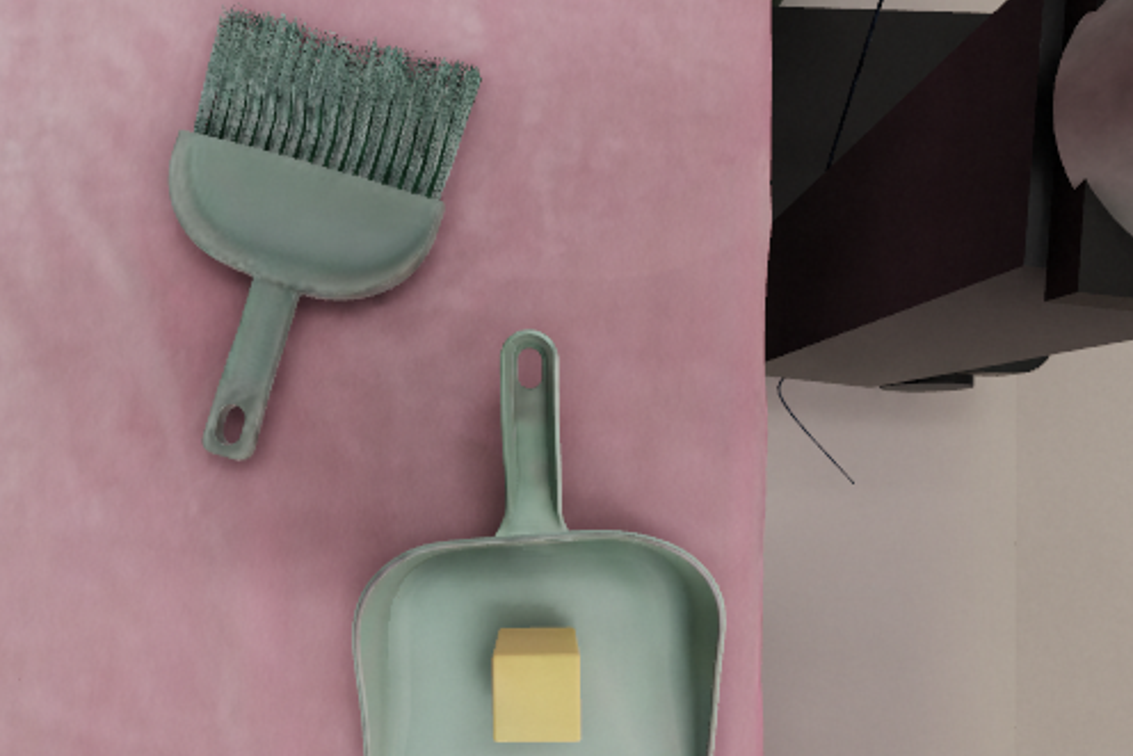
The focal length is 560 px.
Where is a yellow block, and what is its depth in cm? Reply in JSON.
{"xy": [540, 706], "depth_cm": 20.4}
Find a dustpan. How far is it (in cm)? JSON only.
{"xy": [629, 718], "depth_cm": 23.6}
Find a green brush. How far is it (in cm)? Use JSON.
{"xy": [352, 181], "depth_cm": 24.0}
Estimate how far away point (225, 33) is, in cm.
25.1
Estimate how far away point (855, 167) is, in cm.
40.2
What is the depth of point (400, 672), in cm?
23.8
